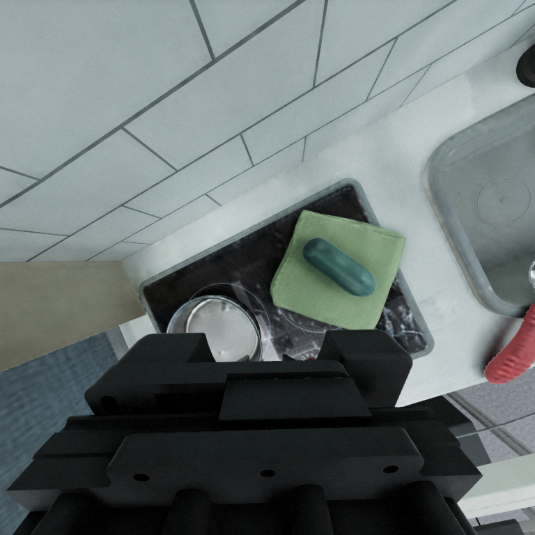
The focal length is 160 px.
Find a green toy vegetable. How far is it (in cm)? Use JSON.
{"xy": [346, 270], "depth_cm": 13.1}
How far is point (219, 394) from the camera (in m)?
0.04
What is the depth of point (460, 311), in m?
0.16
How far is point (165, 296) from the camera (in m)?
0.19
